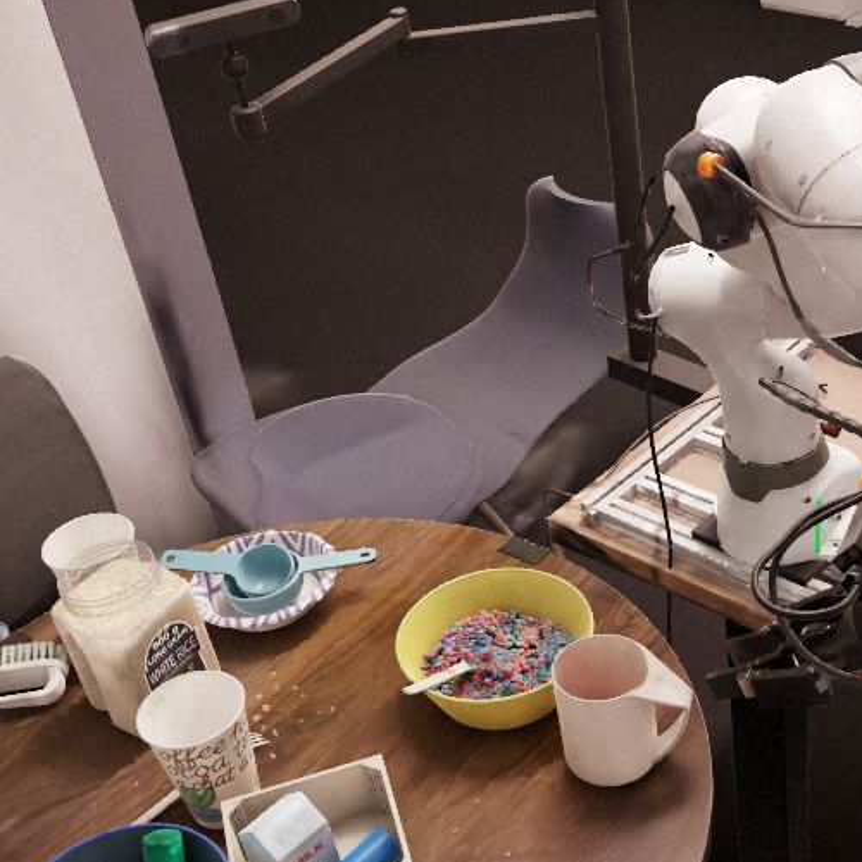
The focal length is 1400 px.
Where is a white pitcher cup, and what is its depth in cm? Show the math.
Location: (605, 707)
Opposite edges: (613, 634), (637, 777)
Span in pixels = sqrt((637 - 613)^2 + (777 - 634)^2) = 145 px
Real span ≈ 11.9 cm
Distance = focal length * real span / span in pixels = 1400 * 11.9 / 145 = 114.9 cm
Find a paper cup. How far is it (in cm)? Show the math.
Location: (199, 730)
Opposite edges: (167, 773), (246, 720)
Span in pixels = sqrt((246 - 167)^2 + (773 - 720)^2) = 95 px
Real span ≈ 7.5 cm
Distance = focal length * real span / span in pixels = 1400 * 7.5 / 95 = 110.5 cm
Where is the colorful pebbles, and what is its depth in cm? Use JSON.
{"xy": [502, 654], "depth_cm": 126.4}
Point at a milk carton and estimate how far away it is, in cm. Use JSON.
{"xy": [292, 828], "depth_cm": 107.5}
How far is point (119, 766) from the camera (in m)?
1.248
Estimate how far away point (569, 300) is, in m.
2.839
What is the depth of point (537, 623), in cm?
128.7
